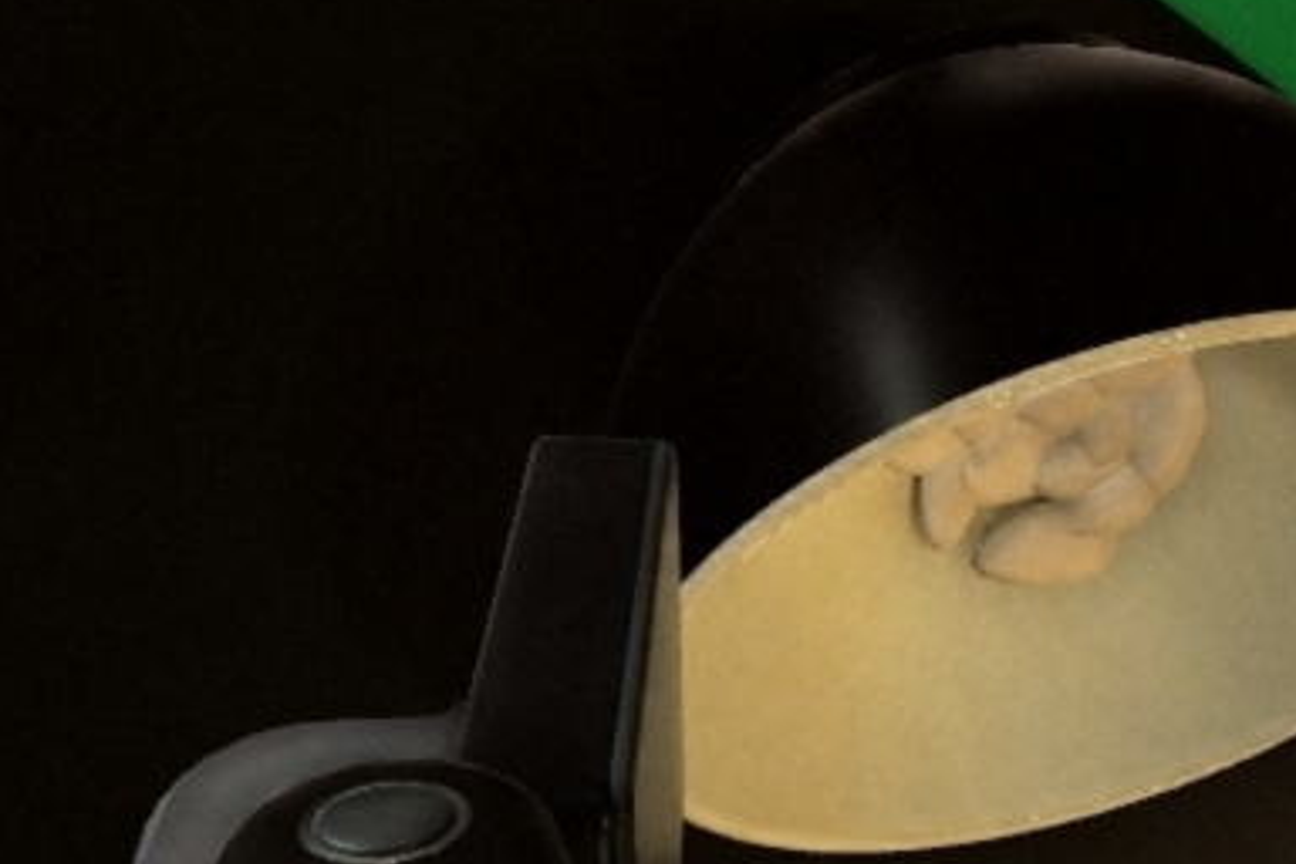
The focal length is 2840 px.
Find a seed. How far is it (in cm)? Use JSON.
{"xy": [1176, 406], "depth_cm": 36.4}
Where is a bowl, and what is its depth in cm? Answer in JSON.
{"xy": [808, 720], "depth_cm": 35.2}
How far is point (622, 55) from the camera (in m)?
0.373
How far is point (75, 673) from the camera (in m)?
0.386
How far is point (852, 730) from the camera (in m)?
0.355
